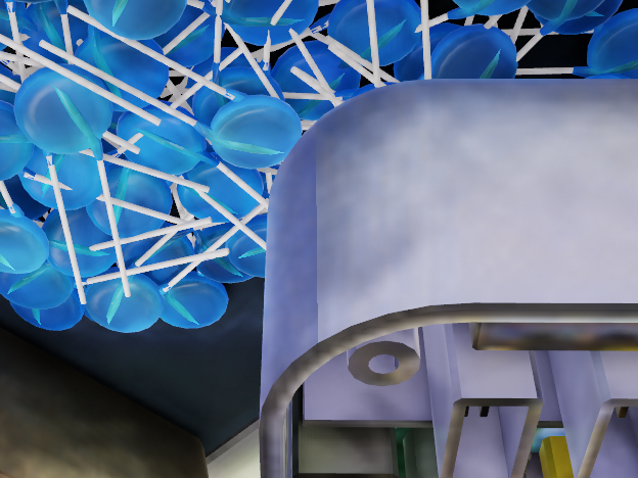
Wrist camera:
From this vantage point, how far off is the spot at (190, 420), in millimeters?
230 mm.
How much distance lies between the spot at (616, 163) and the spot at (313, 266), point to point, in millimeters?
24 mm.
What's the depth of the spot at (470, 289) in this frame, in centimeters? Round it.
8 cm.
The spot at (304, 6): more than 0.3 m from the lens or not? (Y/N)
N.
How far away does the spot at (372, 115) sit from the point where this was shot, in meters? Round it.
0.09 m.
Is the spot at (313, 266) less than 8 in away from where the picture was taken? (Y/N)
Y.
